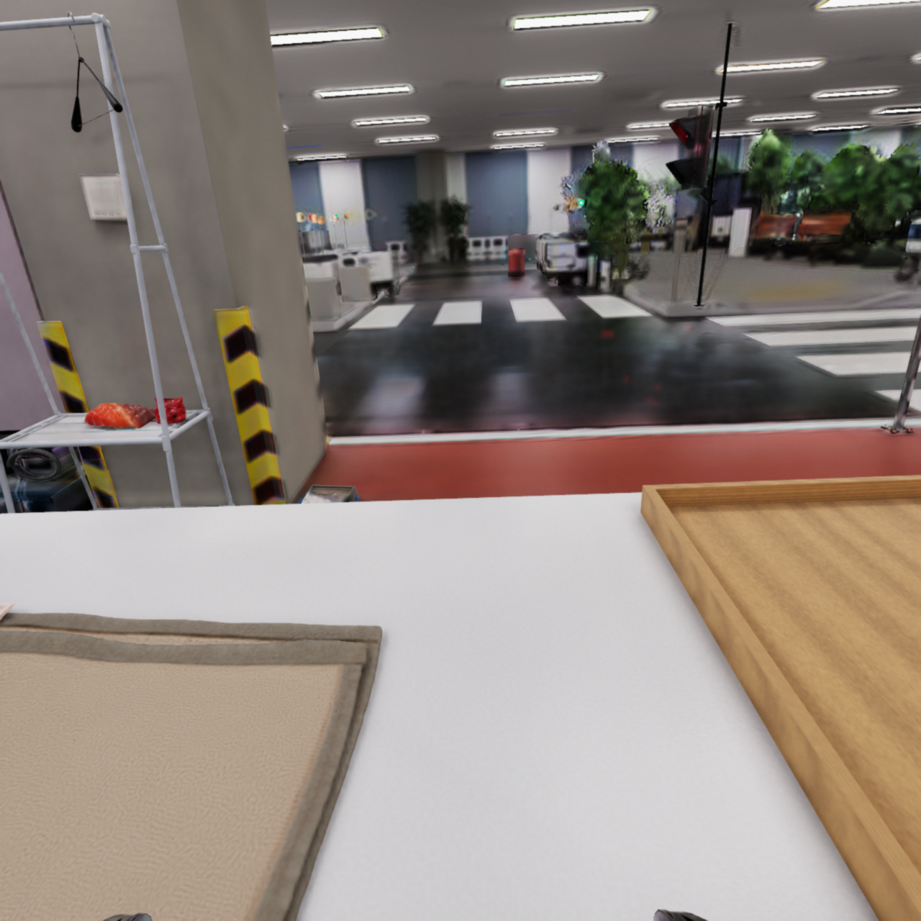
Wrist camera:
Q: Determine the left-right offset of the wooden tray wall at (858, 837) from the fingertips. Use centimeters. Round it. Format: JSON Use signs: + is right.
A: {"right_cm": 16}
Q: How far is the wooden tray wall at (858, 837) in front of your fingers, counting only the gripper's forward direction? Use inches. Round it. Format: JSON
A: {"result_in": 4}
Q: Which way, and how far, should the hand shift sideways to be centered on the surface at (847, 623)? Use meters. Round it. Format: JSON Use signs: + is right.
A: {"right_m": 0.23}
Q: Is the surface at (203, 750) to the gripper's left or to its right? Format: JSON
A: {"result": "left"}
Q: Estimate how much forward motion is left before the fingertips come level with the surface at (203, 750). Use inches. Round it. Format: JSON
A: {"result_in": 7}
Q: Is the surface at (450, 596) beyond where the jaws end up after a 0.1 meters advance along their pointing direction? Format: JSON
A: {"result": true}
